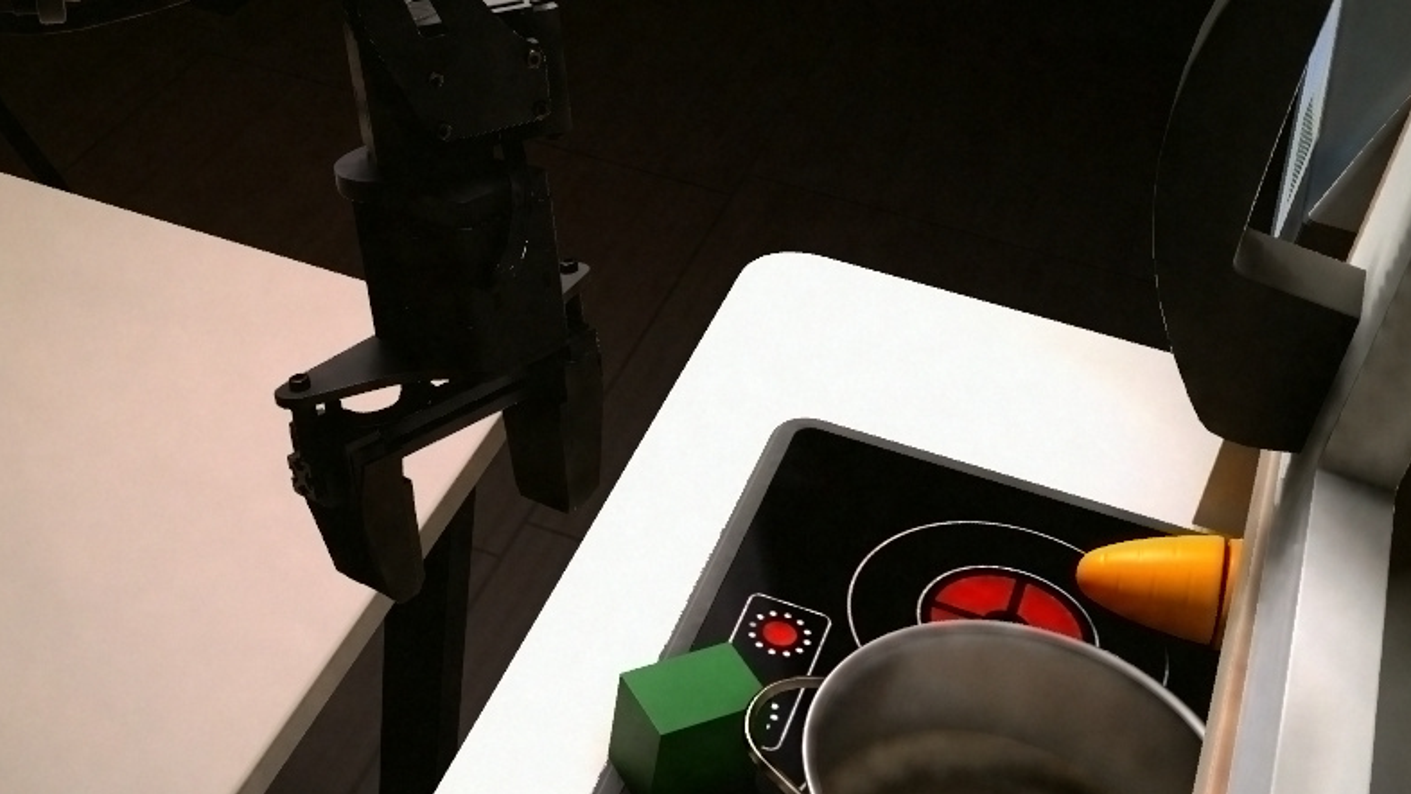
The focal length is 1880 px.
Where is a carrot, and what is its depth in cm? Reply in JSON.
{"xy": [1164, 579], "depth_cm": 61.7}
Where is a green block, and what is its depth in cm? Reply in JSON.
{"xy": [684, 726], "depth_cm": 54.1}
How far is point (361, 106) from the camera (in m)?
0.454
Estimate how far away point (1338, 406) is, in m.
0.242
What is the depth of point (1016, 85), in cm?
211.1
